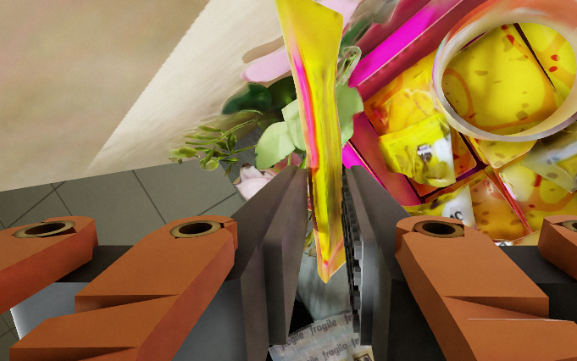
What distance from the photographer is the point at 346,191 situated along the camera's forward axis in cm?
8.3

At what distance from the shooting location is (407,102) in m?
0.238

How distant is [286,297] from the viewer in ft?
0.183

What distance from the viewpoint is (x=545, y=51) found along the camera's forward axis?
0.191 m

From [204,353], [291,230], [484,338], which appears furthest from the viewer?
[291,230]

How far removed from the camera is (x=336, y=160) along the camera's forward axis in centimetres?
10.8

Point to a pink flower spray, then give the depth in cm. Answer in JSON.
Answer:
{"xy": [285, 133], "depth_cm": 19.1}

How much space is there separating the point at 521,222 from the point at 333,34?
0.679ft

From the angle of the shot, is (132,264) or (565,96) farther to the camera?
(565,96)

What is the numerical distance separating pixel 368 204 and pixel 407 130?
192 millimetres

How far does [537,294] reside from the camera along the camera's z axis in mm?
23

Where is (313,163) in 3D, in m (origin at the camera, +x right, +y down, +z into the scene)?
(0.008, -0.005, 0.098)

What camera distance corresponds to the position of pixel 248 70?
0.175 meters

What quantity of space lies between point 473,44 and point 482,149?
0.071 m

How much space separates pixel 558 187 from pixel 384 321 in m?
0.230

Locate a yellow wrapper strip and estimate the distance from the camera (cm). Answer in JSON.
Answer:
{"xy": [319, 41], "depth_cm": 9.3}

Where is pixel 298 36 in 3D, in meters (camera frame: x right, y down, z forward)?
(0.004, -0.039, 0.090)

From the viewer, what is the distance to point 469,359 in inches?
0.73

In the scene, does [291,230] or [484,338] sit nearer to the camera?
[484,338]
